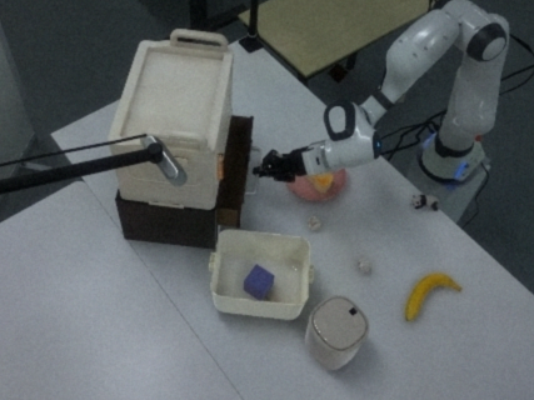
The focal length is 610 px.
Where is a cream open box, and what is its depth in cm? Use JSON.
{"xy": [236, 263], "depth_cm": 169.4}
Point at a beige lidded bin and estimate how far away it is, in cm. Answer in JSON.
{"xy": [329, 320], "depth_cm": 146.5}
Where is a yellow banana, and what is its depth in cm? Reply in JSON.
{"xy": [442, 278], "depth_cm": 166.9}
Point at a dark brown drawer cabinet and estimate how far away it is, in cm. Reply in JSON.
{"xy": [238, 161], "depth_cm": 176.2}
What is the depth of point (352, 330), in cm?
145.2
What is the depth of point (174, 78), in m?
1.538
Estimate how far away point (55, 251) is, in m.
1.694
